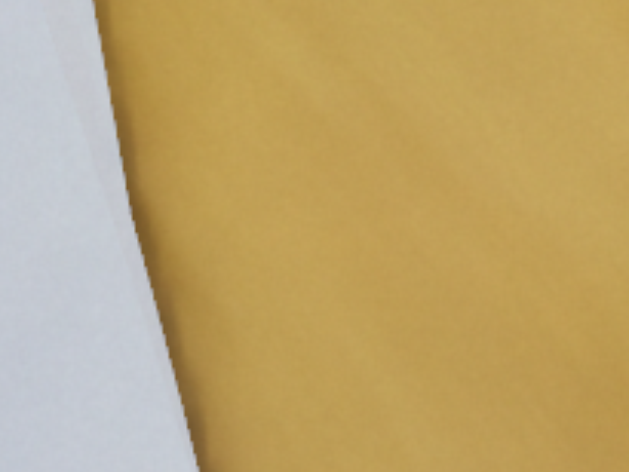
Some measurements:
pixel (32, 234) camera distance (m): 0.158
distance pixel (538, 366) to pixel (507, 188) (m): 0.022
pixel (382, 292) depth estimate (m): 0.154
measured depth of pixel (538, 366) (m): 0.148
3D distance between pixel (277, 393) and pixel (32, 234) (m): 0.031
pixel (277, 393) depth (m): 0.148
